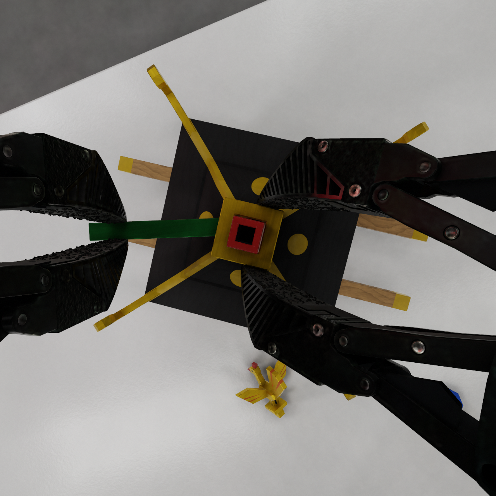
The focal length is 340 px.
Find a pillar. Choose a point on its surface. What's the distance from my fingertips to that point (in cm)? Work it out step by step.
Where the fingertips would meet: pixel (115, 230), depth: about 19.5 cm
Pillar: pixel (249, 239), depth: about 18.3 cm
Forward = object depth - fingertip depth = 18.3 - 19.5 = -1.2 cm
Right of the fingertips: about 7.6 cm
Down from the fingertips: about 0.5 cm
Distance = sqrt(forward^2 + right^2 + down^2) = sqrt((-1.2)^2 + 7.6^2 + 0.5^2) = 7.7 cm
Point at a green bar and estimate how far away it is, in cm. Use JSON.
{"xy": [141, 231], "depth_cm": 19.0}
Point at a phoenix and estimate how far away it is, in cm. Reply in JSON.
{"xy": [273, 394], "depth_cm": 35.7}
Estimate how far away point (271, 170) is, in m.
0.219
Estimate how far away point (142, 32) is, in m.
1.173
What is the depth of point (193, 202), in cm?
22.5
